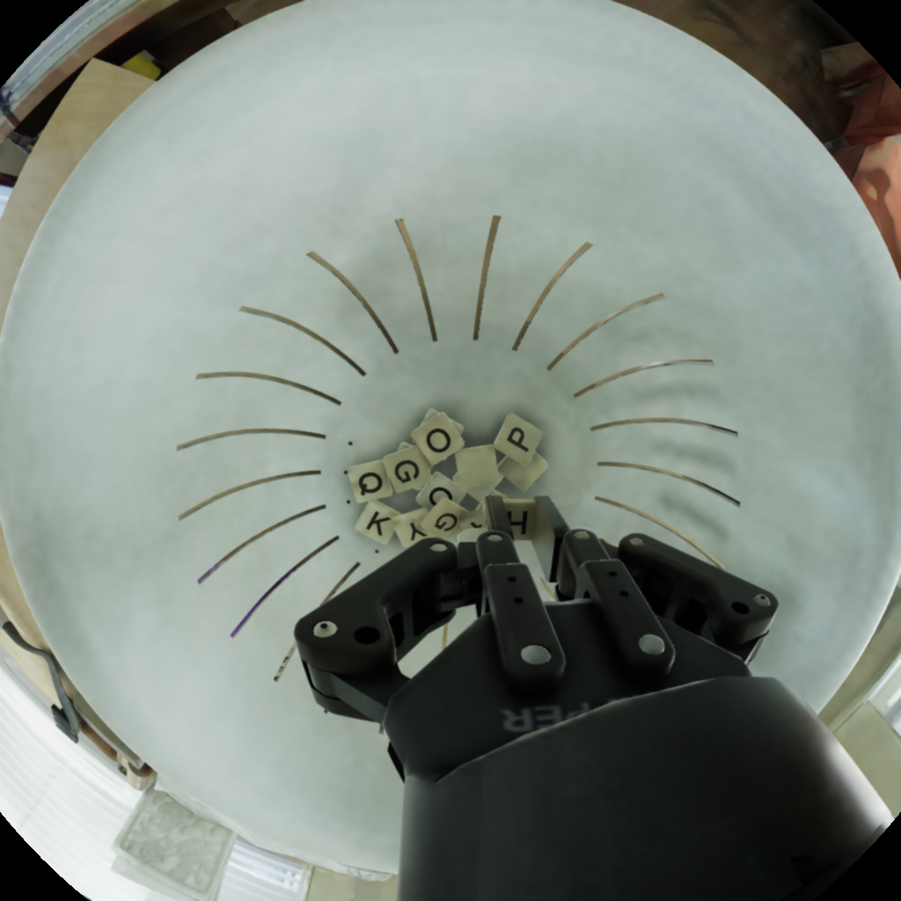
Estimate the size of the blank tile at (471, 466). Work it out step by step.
True span ≈ 1.9 cm
Edge pixels: (457, 469), (496, 463)
Apparent span = √((496 − 457)² + (469 − 463)²) = 39 px
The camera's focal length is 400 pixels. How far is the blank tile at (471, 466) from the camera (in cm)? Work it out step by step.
Depth = focal length × true span / apparent span = 400 × 1.9 / 39 = 19.5 cm
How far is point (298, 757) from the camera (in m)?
0.12
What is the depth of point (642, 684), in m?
0.07
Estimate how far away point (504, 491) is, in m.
0.20
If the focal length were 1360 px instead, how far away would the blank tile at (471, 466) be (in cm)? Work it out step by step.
Depth = focal length × true span / apparent span = 1360 × 1.9 / 39 = 66.3 cm
